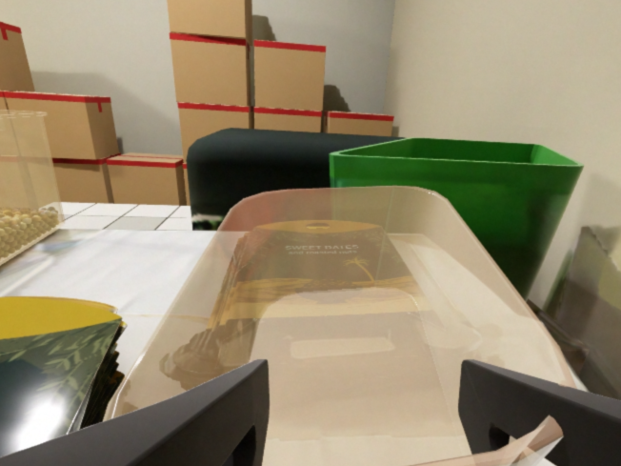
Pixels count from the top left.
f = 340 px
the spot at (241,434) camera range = 55 millimetres
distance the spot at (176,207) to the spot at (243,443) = 1991 millimetres
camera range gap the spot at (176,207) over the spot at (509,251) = 1314 millimetres
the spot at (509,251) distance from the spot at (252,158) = 742 millimetres
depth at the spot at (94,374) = 167 millimetres
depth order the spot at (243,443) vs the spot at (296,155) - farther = The spot at (296,155)
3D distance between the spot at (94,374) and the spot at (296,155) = 933 millimetres
